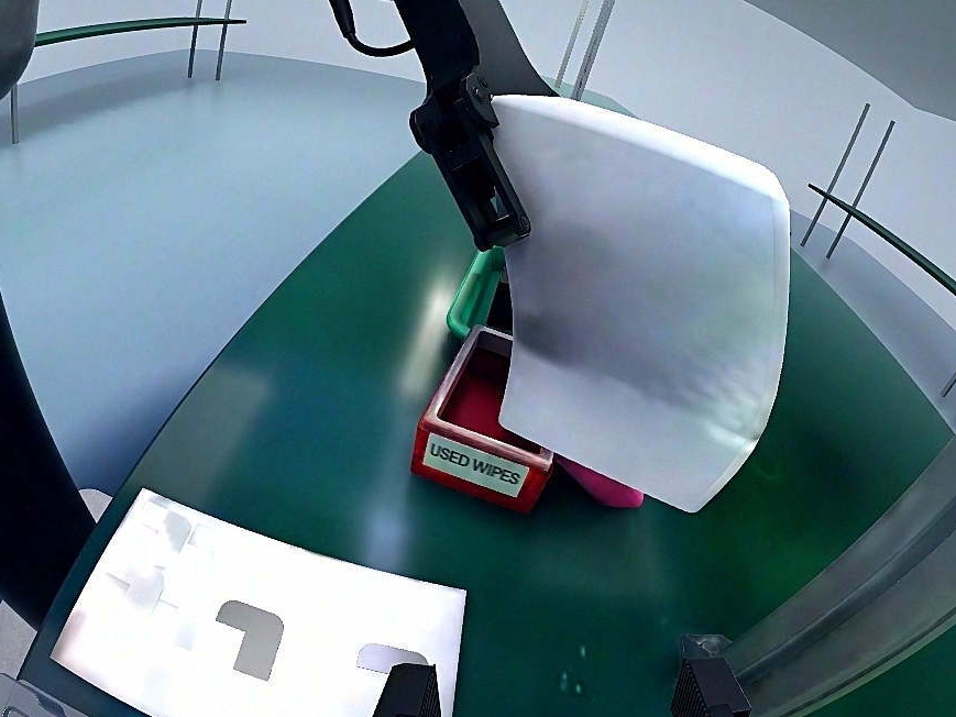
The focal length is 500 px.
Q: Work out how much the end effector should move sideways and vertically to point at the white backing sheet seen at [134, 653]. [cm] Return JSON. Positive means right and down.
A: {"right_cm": -18.4, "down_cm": 7.3}
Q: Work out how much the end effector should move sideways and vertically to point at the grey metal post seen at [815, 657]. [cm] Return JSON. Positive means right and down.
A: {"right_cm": 10.1, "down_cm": 5.1}
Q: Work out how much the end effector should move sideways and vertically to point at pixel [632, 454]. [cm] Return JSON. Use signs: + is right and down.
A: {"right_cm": 3.4, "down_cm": -1.6}
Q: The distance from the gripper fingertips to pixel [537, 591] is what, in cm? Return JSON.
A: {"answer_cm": 17.6}
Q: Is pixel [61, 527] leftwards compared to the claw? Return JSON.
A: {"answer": true}
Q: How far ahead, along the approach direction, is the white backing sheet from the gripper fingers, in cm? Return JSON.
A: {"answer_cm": 4.8}
